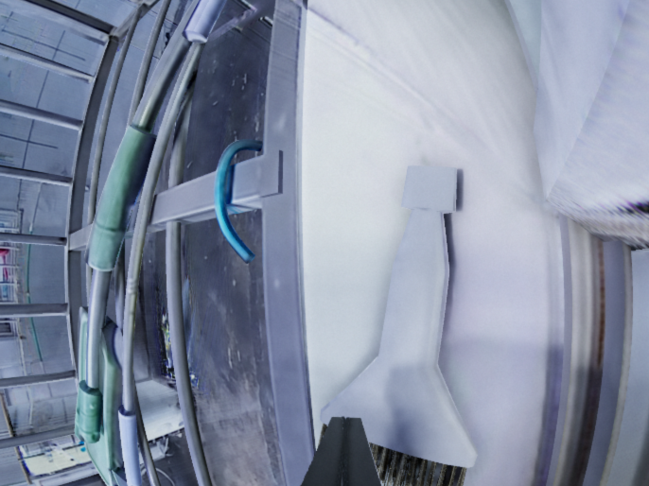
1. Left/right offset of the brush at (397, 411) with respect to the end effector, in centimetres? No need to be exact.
right 2 centimetres
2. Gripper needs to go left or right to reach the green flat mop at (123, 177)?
left
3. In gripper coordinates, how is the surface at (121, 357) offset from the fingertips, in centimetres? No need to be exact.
left 24 centimetres, down 11 centimetres, forward 12 centimetres
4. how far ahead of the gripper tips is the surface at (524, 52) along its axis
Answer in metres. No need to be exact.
0.07 metres
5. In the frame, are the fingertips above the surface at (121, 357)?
no
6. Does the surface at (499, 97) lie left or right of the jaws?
right
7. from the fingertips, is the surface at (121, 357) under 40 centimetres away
yes
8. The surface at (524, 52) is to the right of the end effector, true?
yes
